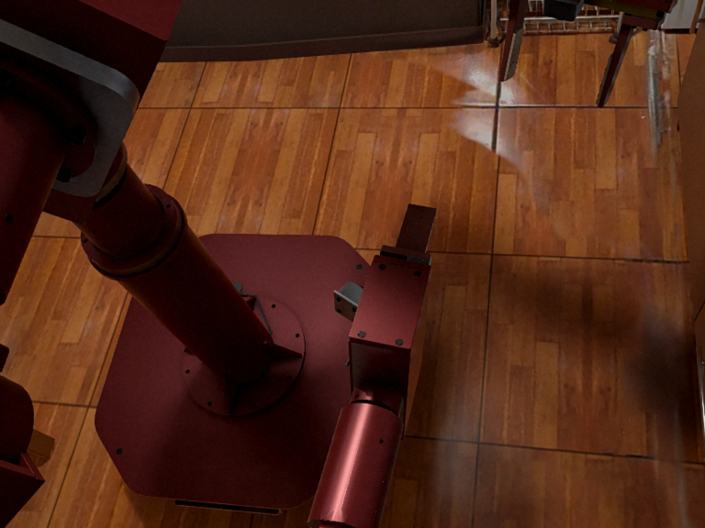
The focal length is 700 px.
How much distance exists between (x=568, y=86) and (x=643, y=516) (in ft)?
3.633

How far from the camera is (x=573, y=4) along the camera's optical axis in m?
0.487

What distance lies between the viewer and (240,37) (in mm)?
2077

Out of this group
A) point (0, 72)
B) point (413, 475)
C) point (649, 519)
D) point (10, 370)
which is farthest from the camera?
point (10, 370)

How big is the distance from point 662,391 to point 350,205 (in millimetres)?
863

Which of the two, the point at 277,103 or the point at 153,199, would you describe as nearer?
the point at 153,199

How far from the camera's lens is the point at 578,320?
5.070 feet

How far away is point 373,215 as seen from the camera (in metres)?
1.790

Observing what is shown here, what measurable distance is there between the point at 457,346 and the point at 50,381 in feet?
3.232

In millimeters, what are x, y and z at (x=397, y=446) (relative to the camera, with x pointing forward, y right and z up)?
(488, 31, -127)

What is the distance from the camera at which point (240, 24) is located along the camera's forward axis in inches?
80.07

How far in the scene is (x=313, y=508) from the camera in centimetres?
45.8

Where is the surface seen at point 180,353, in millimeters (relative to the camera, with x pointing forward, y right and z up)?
(1436, -346, -180)

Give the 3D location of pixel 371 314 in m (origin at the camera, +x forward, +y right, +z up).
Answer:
(0.479, 0.013, -0.035)

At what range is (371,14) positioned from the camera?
195.7 centimetres

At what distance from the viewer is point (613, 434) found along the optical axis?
4.636ft

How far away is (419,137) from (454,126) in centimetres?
10.1

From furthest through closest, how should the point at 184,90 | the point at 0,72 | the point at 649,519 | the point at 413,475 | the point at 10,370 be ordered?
the point at 184,90 > the point at 10,370 > the point at 413,475 > the point at 649,519 > the point at 0,72

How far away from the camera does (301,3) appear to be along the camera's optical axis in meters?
1.946

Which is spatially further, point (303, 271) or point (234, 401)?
point (303, 271)

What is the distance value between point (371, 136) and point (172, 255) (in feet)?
3.421

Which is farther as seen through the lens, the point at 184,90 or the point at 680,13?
the point at 184,90

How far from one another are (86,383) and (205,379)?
48.4 cm
